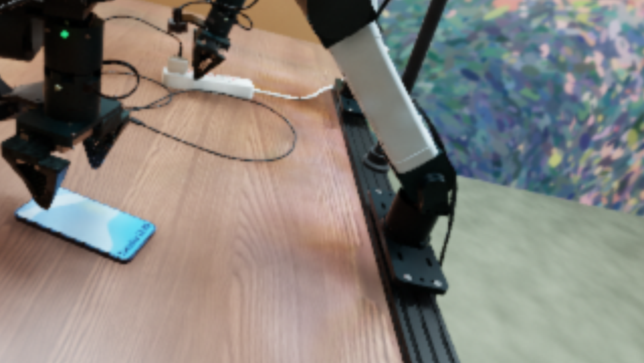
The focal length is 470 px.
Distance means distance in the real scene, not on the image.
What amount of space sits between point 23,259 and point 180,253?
0.176 meters

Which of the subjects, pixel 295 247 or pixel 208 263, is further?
pixel 295 247

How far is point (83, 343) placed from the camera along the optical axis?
1.487 feet

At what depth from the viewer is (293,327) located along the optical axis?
555mm

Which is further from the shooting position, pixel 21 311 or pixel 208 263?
pixel 208 263

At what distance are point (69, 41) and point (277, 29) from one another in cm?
120.2

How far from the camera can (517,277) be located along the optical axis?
2131mm

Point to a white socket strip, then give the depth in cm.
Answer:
(217, 83), 98.9 cm

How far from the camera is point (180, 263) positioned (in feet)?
1.890

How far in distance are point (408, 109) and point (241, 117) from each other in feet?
1.588

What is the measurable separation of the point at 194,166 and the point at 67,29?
1.200 feet

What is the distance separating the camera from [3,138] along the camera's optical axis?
658 mm

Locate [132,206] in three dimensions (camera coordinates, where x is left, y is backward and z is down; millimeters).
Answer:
(264, -629, 33)

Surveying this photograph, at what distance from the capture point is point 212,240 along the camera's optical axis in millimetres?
626

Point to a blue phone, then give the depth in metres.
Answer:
(81,218), 0.568 metres

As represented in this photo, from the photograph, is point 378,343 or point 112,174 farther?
point 112,174

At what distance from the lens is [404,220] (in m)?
0.651

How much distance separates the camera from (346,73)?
50.5 centimetres

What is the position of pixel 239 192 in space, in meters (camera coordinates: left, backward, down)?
(0.134, -0.733, 0.014)
